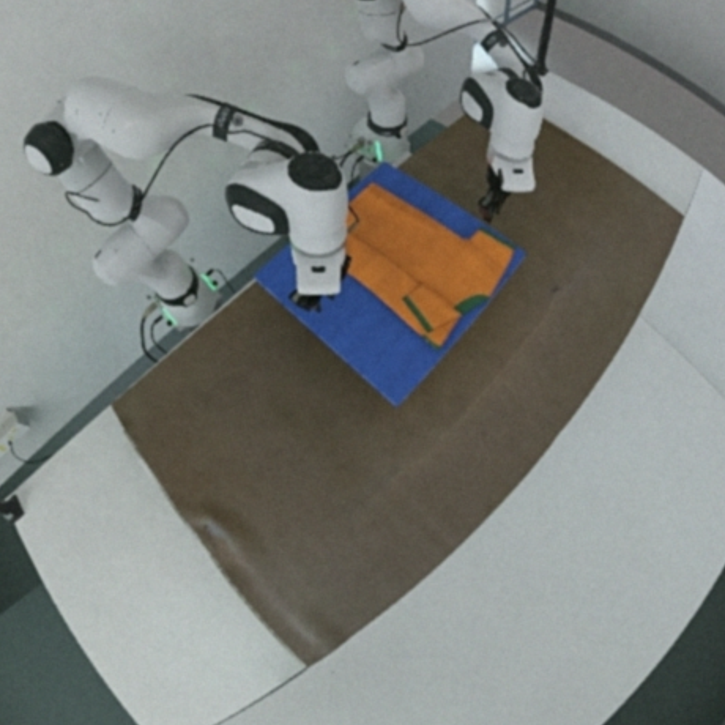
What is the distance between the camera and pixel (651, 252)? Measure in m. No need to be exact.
About 1.04 m

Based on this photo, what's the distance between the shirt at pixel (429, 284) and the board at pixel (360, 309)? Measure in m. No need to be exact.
About 0.16 m

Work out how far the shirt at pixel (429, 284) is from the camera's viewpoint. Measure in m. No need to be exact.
About 0.94 m

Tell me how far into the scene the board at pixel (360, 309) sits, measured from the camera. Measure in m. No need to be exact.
About 0.93 m

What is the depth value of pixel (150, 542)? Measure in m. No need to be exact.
About 0.86 m

